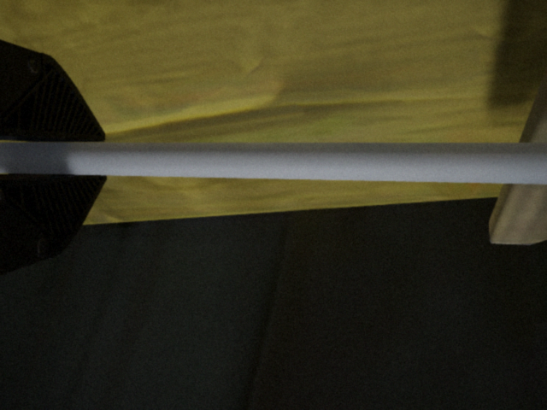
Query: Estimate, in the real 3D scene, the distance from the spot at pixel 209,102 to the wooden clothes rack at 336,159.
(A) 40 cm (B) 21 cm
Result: B
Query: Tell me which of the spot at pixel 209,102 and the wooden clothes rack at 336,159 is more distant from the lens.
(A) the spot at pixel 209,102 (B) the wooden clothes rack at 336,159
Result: A
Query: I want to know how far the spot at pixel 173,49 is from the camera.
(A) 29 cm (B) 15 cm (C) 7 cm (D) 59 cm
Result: A
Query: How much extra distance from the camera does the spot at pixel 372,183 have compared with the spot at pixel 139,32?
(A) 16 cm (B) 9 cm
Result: B
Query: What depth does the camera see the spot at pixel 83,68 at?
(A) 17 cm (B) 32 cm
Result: B
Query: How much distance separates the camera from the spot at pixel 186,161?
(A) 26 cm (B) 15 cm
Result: B
